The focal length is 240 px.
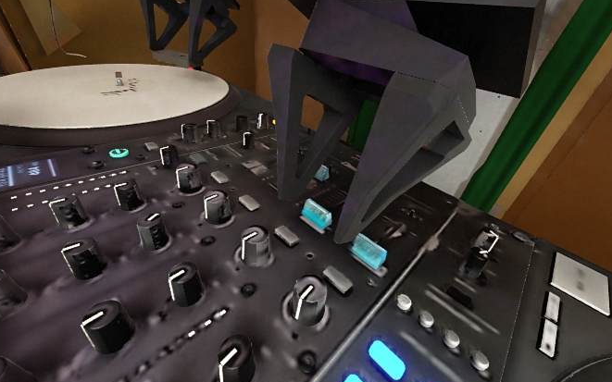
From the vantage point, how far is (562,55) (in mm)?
1214

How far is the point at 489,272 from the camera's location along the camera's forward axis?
151mm

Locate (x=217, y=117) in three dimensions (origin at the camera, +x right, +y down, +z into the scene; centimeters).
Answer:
(-11.5, -9.6, 32.5)

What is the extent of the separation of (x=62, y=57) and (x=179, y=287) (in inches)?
57.52

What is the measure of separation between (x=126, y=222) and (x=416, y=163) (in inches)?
6.76

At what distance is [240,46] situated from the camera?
145.2 centimetres

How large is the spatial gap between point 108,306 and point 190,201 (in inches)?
3.55

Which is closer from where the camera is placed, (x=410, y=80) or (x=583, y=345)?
(x=410, y=80)

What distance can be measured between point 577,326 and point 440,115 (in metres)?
0.163

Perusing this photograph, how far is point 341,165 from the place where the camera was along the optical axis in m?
0.250

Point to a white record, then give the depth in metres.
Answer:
(63, 90), 0.328 metres

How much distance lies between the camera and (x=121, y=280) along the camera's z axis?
12.3 cm

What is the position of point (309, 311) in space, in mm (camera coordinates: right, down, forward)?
(2, 52, 107)

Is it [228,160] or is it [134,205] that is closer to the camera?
[134,205]

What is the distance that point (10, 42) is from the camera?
2.557 ft

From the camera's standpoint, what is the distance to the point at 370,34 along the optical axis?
0.088m

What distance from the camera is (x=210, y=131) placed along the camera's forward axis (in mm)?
266

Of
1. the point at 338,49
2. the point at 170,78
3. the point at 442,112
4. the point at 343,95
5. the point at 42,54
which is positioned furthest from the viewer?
the point at 42,54
